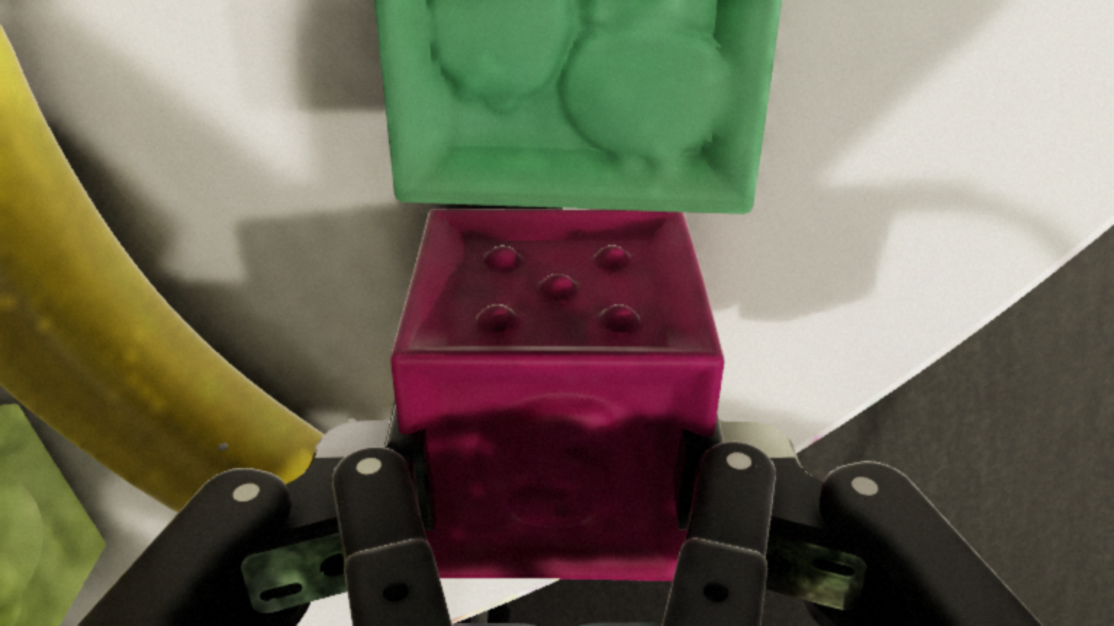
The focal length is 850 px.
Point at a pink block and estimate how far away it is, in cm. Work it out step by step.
Position in the image: (598, 386)
Endpoints: (394, 391), (719, 396)
Span in the image = sqrt((719 - 394)^2 + (396 - 391)^2) = 325 px
Physical span: about 5.4 cm
Depth = focal length * physical span / span in the image = 850 * 5.4 / 325 = 14.1 cm
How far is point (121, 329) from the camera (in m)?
0.175
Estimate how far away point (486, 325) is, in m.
0.150
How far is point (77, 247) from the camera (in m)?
0.169
